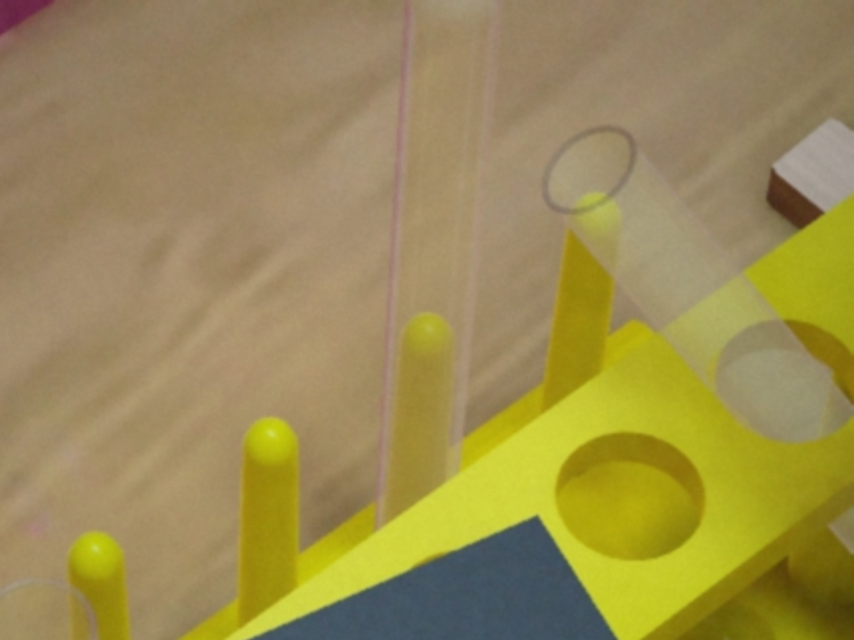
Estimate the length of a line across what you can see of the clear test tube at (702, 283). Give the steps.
True span: about 1.5 cm
Endpoints: (653, 325), (732, 260)
Span in the image = sqrt((732 - 653)^2 + (325 - 260)^2) = 102 px
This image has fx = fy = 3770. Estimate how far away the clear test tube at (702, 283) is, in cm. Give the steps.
Distance from the camera = focal length * true span / span in the image = 3770 * 1.5 / 102 = 55.4 cm
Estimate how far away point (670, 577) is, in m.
0.55
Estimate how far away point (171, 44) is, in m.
0.71
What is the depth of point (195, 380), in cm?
67.1
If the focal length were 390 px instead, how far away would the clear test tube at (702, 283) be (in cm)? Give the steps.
Distance from the camera = focal length * true span / span in the image = 390 * 1.5 / 102 = 5.7 cm
